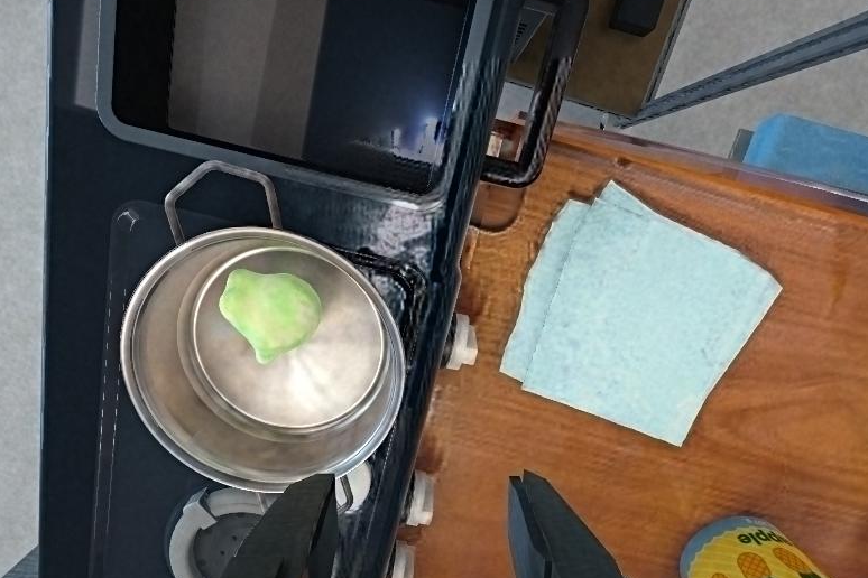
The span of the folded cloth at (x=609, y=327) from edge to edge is 12.1 cm.
